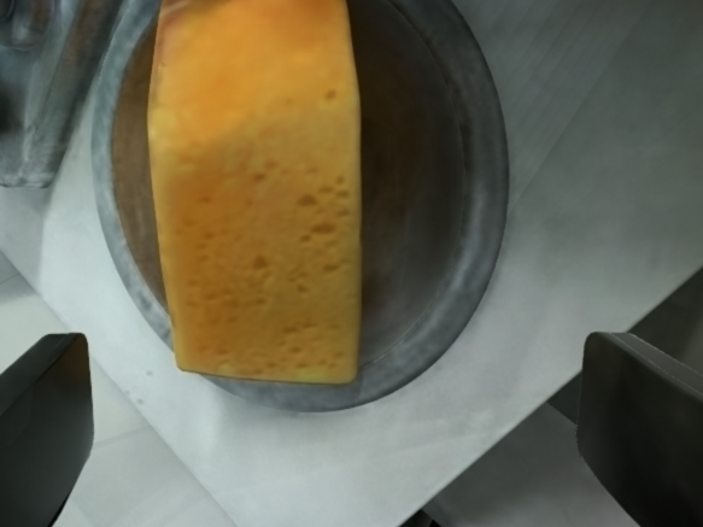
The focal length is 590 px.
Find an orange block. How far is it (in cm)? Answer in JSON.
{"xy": [242, 199], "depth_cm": 14.9}
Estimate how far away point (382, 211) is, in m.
0.238
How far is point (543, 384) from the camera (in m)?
0.167
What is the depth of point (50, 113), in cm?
23.5
